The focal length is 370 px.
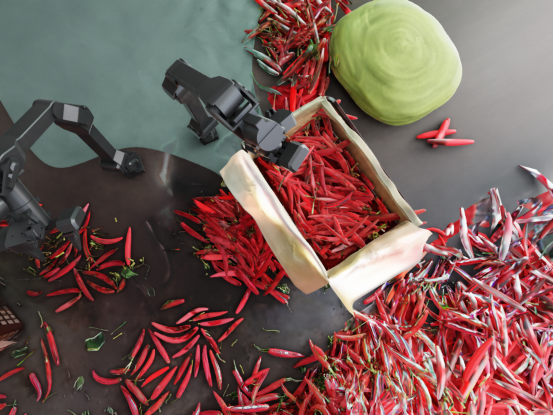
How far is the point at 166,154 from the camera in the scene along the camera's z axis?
1.29 meters

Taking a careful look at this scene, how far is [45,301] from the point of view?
121.8cm

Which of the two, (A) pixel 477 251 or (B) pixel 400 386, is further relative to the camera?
(A) pixel 477 251

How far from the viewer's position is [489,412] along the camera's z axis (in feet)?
3.13

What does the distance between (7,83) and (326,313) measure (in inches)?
55.48

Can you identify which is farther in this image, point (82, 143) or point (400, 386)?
point (82, 143)

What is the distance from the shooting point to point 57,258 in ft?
4.04

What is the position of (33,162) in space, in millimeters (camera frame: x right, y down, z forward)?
(-862, -158, 1302)

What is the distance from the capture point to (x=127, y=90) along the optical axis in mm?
1333

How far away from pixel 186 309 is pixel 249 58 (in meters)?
0.91

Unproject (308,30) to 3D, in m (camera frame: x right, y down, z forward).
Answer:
(0.112, -0.616, 1.281)

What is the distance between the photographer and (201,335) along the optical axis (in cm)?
118.2

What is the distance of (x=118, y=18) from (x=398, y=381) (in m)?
1.55

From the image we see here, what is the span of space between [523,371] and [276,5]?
1.40m

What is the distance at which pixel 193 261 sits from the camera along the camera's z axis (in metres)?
1.22

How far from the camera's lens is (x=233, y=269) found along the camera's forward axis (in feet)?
3.91

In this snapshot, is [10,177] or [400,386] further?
[400,386]

